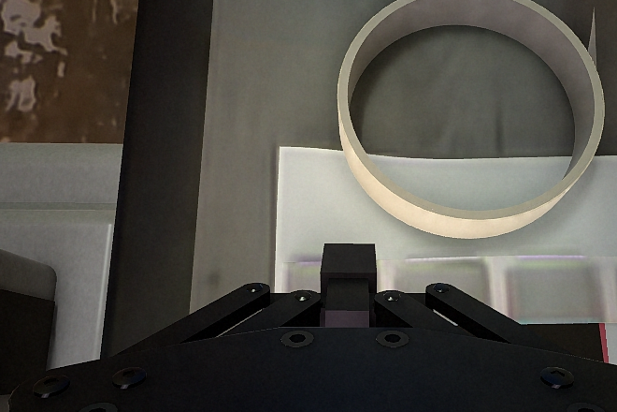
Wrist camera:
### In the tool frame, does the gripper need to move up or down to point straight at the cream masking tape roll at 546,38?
To aim directly at the cream masking tape roll at 546,38, the end effector must shift, in its own frame, up.

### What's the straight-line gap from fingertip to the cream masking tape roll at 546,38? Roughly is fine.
Around 11 centimeters to the cream masking tape roll at 546,38.

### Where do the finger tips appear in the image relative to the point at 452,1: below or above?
In the image, the finger tips are below the point at 452,1.

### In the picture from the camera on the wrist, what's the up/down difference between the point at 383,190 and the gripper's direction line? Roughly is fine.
The point at 383,190 is 1 centimeter up.

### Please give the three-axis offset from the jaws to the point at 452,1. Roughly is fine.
Looks like 3 centimeters right, 6 centimeters up and 8 centimeters forward.

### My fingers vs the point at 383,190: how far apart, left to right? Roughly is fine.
1 centimeter right or so.

